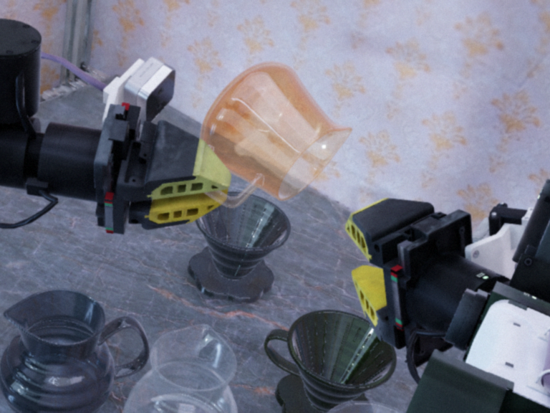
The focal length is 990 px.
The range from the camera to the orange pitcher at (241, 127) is 76.9 cm.
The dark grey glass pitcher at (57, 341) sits 95.9 cm from the camera.
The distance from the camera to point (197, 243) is 116.0 cm.
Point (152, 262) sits 111.6 cm from the camera.
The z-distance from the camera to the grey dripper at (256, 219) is 111.3 cm.
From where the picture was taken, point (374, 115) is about 121.8 cm away.
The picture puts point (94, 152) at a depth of 74.6 cm.
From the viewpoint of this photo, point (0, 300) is 101.4 cm away.
